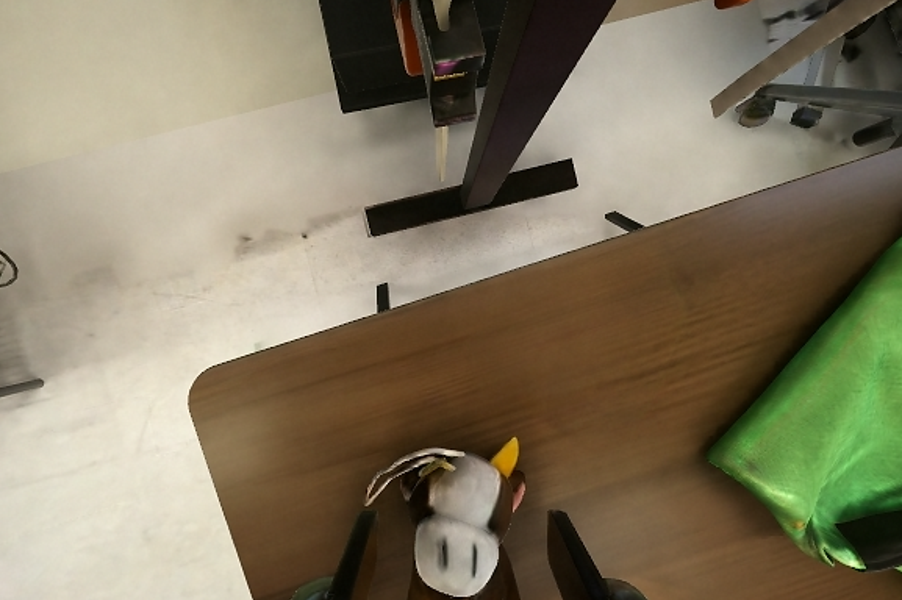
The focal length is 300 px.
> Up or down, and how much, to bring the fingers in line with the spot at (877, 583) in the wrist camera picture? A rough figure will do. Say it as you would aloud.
Four centimetres down
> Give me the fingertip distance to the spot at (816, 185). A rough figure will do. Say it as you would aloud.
Twenty-two centimetres
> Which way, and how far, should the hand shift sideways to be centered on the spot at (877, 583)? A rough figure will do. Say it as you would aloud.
Twenty centimetres right
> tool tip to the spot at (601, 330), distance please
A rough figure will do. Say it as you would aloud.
Ten centimetres
